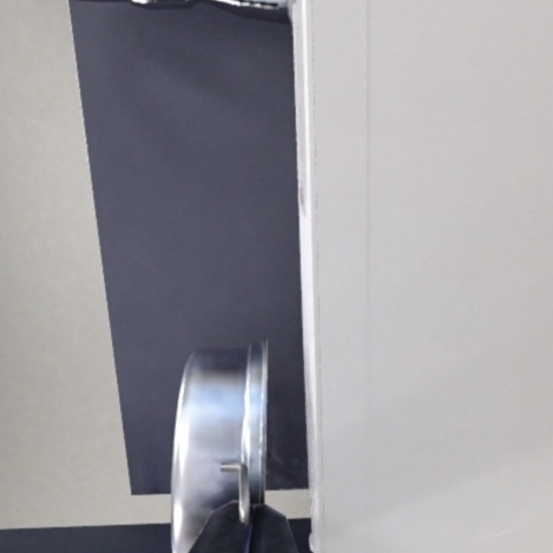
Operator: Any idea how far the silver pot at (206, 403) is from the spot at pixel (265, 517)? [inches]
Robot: roughly 1.7 in
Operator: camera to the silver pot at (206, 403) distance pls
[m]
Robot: roughly 0.190 m
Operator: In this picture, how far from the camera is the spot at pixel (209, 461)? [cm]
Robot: roughly 18.1 cm
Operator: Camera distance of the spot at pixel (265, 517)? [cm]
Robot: roughly 16.1 cm
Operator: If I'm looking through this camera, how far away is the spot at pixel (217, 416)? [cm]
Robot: roughly 18.7 cm
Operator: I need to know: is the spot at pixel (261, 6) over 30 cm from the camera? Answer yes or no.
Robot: no
